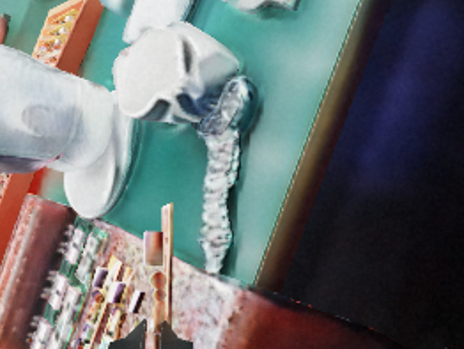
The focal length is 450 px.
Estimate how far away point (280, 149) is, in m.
0.27
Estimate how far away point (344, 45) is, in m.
0.25
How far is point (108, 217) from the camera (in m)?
0.41
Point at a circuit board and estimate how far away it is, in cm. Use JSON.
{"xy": [162, 302], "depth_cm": 20.1}
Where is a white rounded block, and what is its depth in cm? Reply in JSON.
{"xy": [163, 77], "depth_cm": 27.9}
